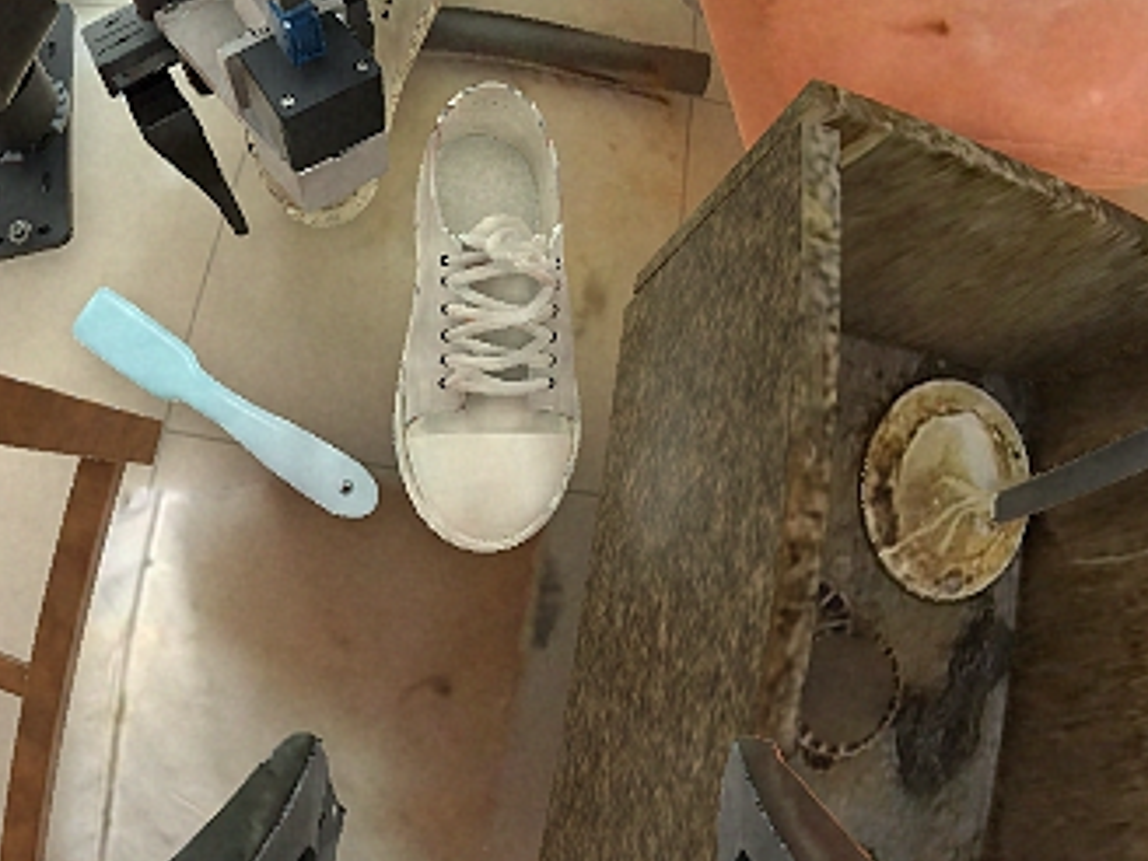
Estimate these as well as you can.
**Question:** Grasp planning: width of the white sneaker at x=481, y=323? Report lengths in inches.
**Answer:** I'd put it at 3 inches.

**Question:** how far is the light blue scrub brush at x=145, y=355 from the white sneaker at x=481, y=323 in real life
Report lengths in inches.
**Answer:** roughly 8 inches

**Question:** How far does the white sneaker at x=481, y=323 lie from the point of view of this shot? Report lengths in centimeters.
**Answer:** Depth: 40 centimeters.

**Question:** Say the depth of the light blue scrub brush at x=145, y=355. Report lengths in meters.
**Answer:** 0.42 meters or so.

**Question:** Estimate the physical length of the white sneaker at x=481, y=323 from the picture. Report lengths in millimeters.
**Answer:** Roughly 259 millimeters.

